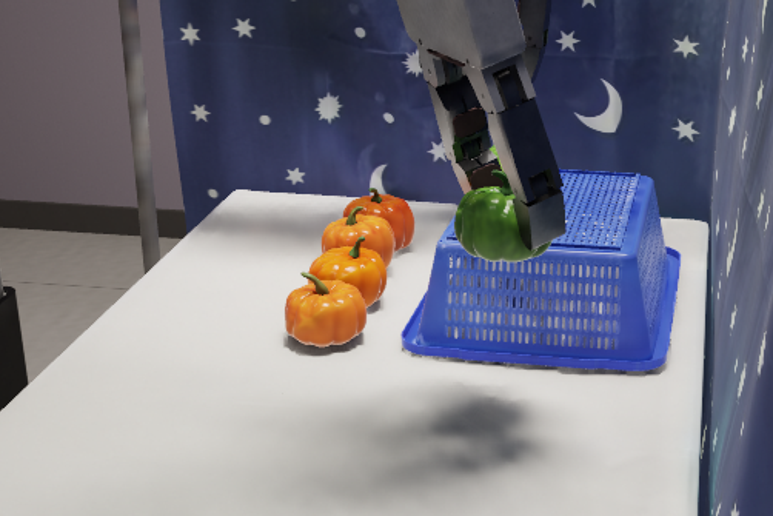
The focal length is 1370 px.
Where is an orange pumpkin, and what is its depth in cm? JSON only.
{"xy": [311, 311], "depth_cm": 132.0}
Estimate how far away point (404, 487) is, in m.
1.099
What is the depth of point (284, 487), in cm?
109.4
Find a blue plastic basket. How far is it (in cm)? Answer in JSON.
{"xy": [636, 267], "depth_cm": 130.7}
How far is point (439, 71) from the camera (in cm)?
114.3
